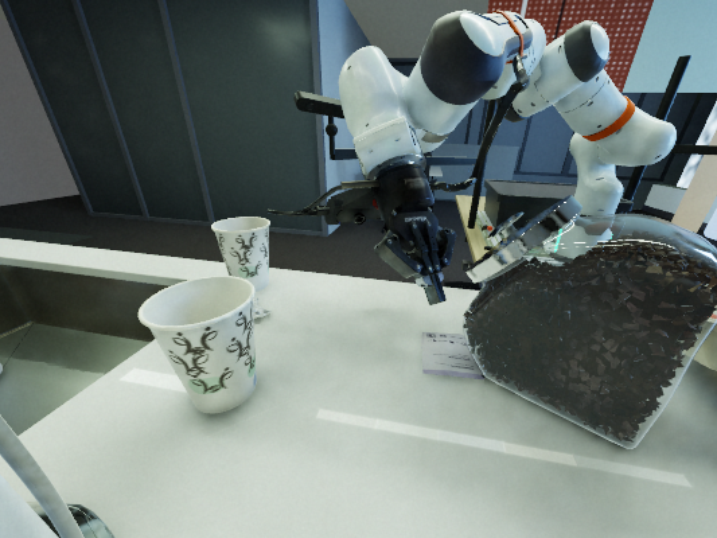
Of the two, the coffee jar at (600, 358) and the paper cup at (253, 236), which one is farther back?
The paper cup.
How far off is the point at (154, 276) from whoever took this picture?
About 56.4 cm.
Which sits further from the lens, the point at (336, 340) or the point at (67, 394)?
The point at (67, 394).
